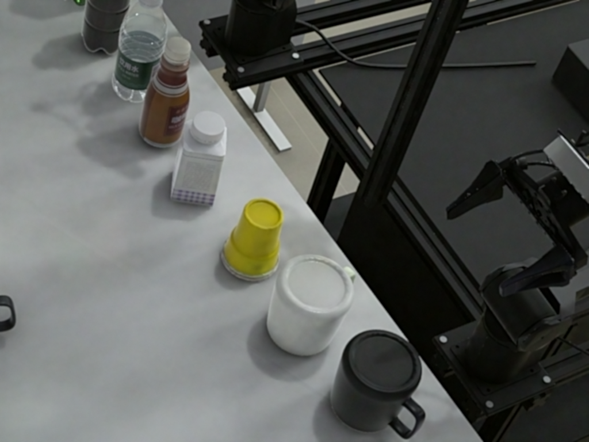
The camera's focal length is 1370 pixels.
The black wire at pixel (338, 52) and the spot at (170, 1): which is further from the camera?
The spot at (170, 1)
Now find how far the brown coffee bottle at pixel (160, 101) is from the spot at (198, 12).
0.85 metres
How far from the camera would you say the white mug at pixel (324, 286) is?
1.60 metres
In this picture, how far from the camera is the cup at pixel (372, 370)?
1.54 metres
